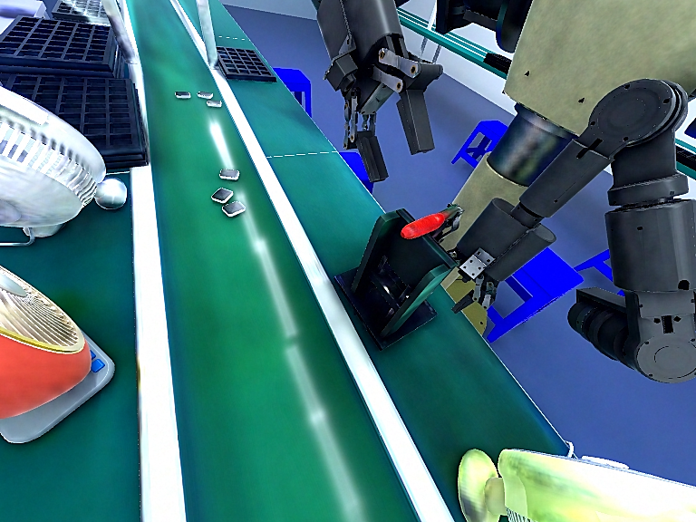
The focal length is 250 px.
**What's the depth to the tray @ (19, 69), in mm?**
~727mm

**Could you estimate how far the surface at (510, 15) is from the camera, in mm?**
~473mm

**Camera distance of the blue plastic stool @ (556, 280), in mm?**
~1137mm

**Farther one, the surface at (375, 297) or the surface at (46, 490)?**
the surface at (375, 297)

